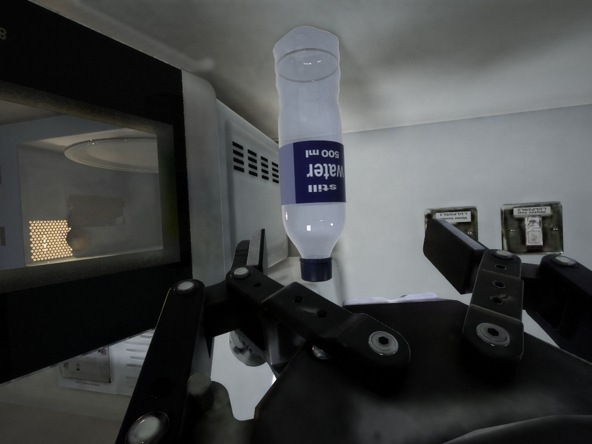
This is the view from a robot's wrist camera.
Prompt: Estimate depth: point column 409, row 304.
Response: 9 cm.

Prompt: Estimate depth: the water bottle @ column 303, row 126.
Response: 25 cm.

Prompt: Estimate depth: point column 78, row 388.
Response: 77 cm.

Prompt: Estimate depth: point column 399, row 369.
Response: 6 cm.

